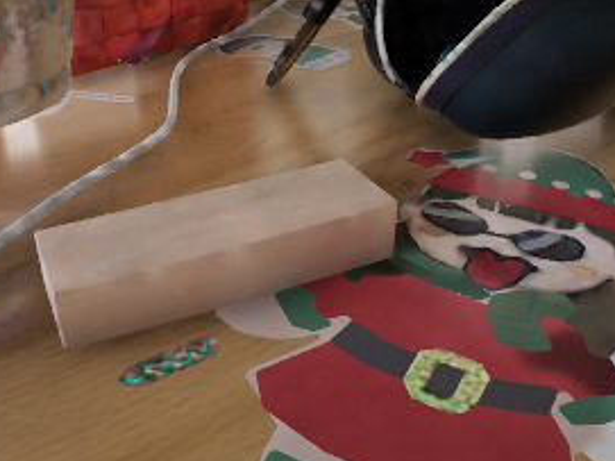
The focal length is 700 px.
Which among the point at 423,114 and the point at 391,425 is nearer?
the point at 391,425

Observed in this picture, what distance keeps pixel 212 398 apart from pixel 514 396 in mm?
54

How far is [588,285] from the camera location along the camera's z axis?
5.86 inches

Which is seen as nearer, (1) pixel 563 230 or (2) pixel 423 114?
(1) pixel 563 230

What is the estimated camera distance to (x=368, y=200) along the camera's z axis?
0.15 m

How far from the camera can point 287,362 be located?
0.422ft

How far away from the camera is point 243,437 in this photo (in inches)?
4.44

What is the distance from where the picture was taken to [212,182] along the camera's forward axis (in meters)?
0.19

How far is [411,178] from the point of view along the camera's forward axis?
0.19 metres

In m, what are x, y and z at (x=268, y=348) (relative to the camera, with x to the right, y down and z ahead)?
(-0.007, 0.023, 0.132)

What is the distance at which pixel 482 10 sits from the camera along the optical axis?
0.28 m

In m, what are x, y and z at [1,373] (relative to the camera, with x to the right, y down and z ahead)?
(-0.058, 0.028, 0.123)

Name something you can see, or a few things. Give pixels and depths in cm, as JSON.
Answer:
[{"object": "wooden block", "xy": [182, 246], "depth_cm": 13.6}]

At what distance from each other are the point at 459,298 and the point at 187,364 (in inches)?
2.29

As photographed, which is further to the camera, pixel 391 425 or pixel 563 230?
pixel 563 230

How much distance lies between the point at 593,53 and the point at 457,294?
91 millimetres

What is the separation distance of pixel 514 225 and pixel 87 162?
0.12 meters

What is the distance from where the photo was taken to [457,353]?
0.429ft
